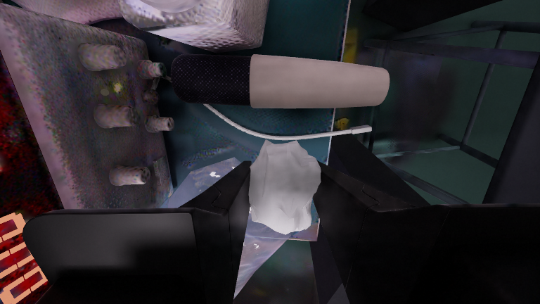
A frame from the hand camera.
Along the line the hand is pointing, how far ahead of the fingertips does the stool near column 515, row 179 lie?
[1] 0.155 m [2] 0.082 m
1

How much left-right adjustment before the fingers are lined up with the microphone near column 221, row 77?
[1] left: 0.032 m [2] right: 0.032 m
1

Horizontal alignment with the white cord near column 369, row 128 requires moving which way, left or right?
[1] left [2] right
2

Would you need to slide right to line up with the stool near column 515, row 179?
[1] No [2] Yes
2

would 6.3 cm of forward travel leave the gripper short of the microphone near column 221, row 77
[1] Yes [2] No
2

